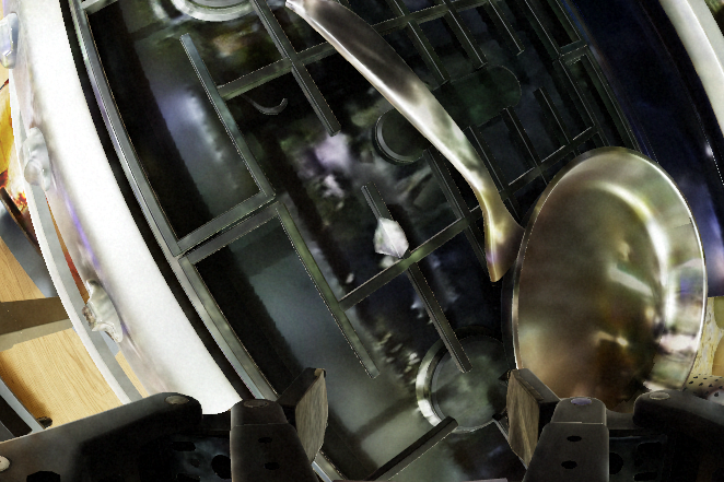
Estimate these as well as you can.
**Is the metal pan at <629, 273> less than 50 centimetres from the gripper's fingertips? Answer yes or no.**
yes

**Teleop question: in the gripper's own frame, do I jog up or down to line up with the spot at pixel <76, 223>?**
up

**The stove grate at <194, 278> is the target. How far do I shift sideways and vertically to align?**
left 13.9 centimetres / up 3.5 centimetres

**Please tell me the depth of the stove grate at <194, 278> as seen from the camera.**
22.7 centimetres

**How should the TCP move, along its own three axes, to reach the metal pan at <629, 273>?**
right 21.7 centimetres / up 3.2 centimetres / forward 24.0 centimetres

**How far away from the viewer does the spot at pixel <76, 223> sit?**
20.8 centimetres

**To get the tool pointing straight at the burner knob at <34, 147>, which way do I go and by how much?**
left 26.9 centimetres / up 11.8 centimetres

